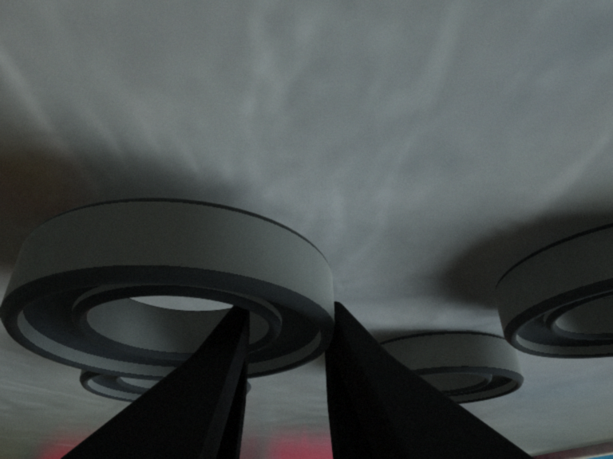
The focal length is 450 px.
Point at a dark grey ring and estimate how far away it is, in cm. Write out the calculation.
Pixel: (273, 276)
Endpoints: (6, 289), (332, 289)
Apparent span = 332 - 6 = 326 px
Real span ≈ 6.2 cm
Distance from the camera = focal length · real span / apparent span = 450 · 6.2 / 326 = 8.6 cm
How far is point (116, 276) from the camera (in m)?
0.076
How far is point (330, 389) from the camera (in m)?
0.108
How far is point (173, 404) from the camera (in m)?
0.065
